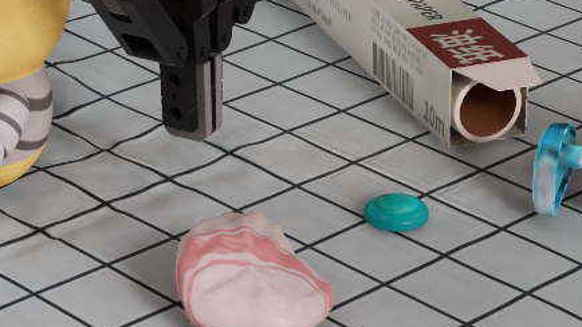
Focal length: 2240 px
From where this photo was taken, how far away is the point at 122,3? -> 905mm
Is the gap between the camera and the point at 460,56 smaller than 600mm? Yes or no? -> no
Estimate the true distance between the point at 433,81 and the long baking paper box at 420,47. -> 20mm
